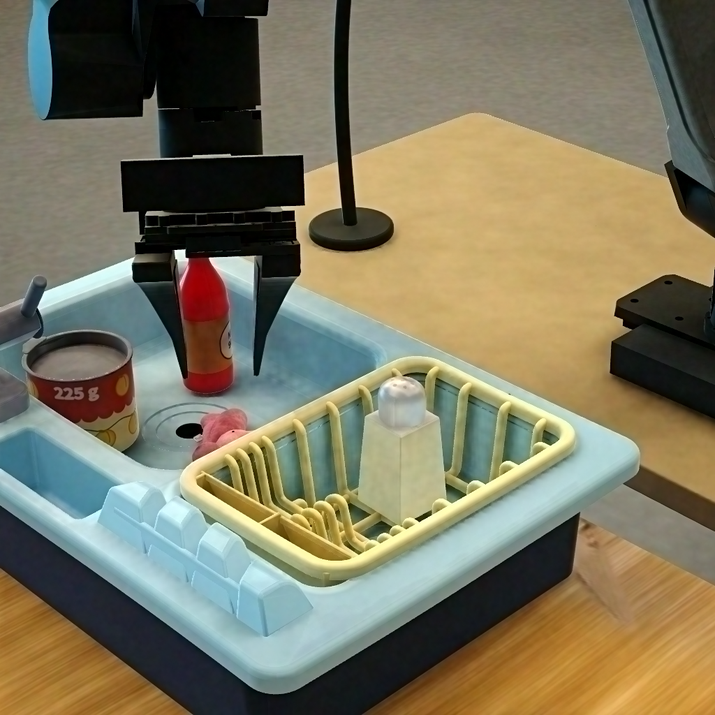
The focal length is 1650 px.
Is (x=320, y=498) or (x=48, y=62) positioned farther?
(x=320, y=498)

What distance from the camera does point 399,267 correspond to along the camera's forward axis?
133.3 cm

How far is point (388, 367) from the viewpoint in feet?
3.108

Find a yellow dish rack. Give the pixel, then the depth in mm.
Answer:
(330, 568), 784 mm

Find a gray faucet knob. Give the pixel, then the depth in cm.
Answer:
(30, 301), 91.4 cm

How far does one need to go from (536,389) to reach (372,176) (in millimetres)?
403

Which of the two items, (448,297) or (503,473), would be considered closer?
(503,473)

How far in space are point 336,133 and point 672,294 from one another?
0.315 metres

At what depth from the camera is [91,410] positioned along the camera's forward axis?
0.968 m

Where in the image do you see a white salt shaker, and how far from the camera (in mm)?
(391, 483), 896 mm

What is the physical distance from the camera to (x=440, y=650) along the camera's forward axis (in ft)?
2.797

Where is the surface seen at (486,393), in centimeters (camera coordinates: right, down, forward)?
(7.2, 2.0, 92.3)

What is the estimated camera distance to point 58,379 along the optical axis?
37.69 inches

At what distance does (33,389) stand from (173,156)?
0.176 metres

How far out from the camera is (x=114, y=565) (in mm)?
804

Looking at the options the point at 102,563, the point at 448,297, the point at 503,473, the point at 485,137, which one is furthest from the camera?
the point at 485,137

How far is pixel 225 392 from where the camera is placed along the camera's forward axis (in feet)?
3.459

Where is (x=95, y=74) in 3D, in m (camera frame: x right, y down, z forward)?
(-0.135, -0.146, 0.854)

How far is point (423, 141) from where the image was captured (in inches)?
61.71

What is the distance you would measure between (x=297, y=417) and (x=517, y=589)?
0.151 meters
